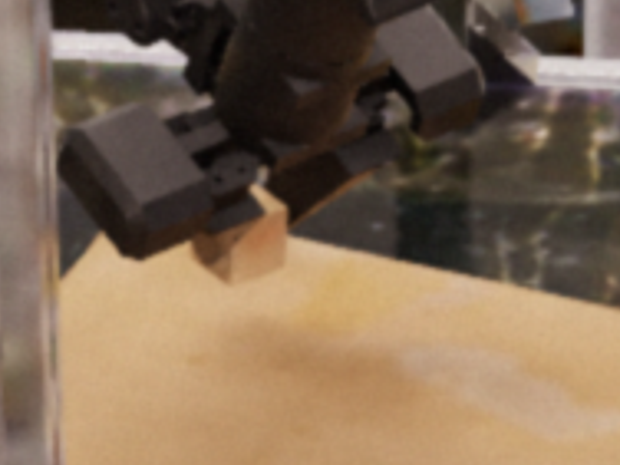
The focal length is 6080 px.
- Need to know how much deeper point [522, 28] is than point [476, 166]. Give it in metres.
- Point [522, 28] sits 0.49 meters further back.
- the depth at point [37, 374] in metres?
- I'd say 1.55 meters.
- If I'm looking through this camera, how far away is point [159, 11] in metres?
- 2.52 meters from the camera.
- From where this photo was taken, how far away is point [446, 120] in metres?
- Estimated at 2.57 meters.
- What's the distance between point [499, 173] and point [446, 120] in metres?
- Straight line: 0.17 meters.
- How far apart, point to point, are point [248, 235] and point [37, 374] in metres?
- Somewhere around 1.05 meters.
